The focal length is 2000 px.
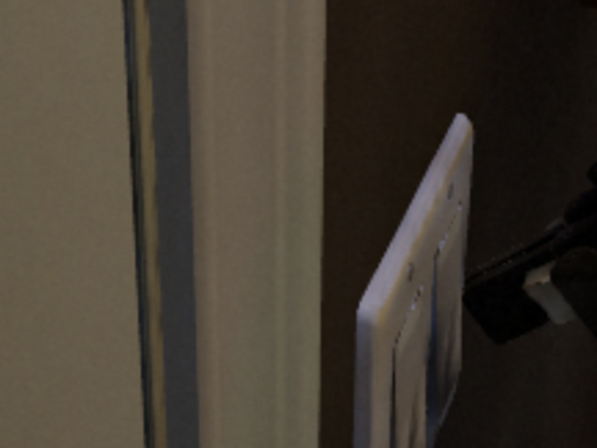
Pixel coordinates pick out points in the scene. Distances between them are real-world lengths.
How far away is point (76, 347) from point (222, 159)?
2.10 inches

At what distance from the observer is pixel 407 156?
571 mm

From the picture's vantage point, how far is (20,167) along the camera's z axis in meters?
0.310

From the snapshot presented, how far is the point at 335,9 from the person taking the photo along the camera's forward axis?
46.7cm

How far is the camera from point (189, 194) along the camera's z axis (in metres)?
0.370

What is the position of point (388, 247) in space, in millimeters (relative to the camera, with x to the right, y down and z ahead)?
(25, 7, 568)

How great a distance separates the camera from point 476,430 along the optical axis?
789 mm

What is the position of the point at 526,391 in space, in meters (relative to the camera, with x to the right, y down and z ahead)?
(0.104, 0.077, 0.914)

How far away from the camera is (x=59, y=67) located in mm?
318

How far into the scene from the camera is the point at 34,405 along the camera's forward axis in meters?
0.332

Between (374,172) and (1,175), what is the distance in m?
0.240

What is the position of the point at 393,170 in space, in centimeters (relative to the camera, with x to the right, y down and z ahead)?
(2.6, -1.5, 55.7)

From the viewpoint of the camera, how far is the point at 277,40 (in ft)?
1.268

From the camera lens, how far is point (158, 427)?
39.7cm
